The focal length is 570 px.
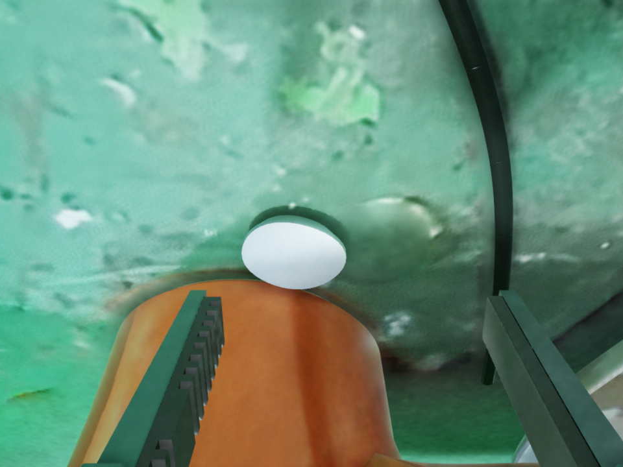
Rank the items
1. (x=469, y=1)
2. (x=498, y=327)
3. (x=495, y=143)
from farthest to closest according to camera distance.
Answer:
(x=495, y=143), (x=469, y=1), (x=498, y=327)

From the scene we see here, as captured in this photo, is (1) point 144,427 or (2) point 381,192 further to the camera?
(2) point 381,192

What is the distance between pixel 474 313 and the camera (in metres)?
0.257

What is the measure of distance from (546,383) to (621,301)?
176mm

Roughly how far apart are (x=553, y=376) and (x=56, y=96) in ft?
0.542

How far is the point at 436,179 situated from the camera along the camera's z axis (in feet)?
0.662

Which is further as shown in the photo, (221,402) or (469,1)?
(221,402)

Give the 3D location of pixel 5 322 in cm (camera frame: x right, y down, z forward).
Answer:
(-14.6, 4.3, 27.7)

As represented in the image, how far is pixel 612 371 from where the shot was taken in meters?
0.230

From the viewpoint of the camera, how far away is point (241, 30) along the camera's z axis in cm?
16.5

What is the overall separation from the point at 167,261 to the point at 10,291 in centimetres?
7.9

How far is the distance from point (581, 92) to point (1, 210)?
211mm

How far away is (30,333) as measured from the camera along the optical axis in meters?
0.283

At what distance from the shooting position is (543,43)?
0.164 m

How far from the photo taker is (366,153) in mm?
195

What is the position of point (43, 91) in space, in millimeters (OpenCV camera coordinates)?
(-85, -45, 183)

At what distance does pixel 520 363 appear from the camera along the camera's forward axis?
0.105 meters

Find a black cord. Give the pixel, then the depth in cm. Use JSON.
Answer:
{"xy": [477, 80], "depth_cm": 16.8}
